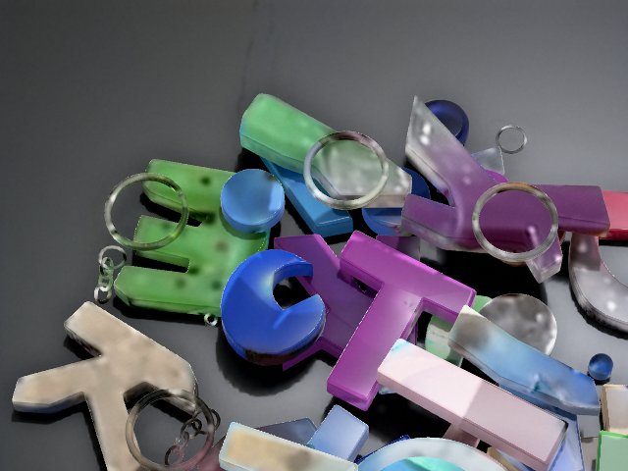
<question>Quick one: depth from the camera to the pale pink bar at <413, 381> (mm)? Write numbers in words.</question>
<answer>Six hundred twenty-four millimetres</answer>
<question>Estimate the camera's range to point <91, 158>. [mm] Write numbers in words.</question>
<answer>Six hundred eighty-five millimetres</answer>
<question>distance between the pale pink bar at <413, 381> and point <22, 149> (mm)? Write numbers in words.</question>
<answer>One hundred forty-nine millimetres</answer>
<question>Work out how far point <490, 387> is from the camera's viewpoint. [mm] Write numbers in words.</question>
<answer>Six hundred twenty-two millimetres</answer>
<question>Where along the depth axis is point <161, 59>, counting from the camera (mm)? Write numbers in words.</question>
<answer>Seven hundred millimetres</answer>
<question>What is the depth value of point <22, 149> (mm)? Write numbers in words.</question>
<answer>Six hundred eighty-seven millimetres</answer>
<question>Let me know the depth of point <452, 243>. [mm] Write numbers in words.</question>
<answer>Six hundred forty-six millimetres</answer>
